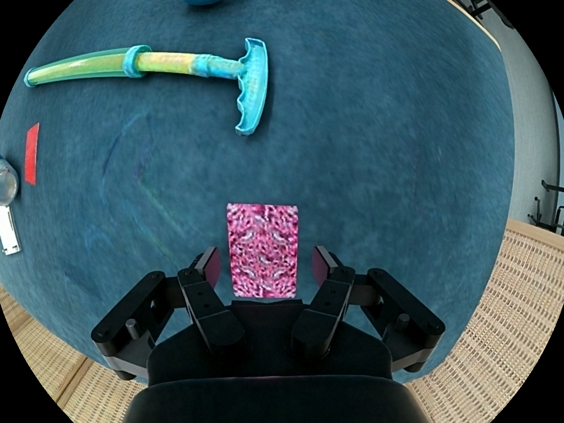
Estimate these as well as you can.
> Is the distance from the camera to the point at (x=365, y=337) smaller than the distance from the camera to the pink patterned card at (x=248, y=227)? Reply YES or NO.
YES
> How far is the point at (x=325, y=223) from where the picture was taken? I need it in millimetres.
169 millimetres
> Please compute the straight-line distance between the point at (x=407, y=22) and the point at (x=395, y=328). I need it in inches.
11.5 inches
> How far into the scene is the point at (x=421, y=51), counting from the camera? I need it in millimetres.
139 millimetres
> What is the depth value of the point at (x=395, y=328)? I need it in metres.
0.066 metres
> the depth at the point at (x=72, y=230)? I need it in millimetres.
150 millimetres
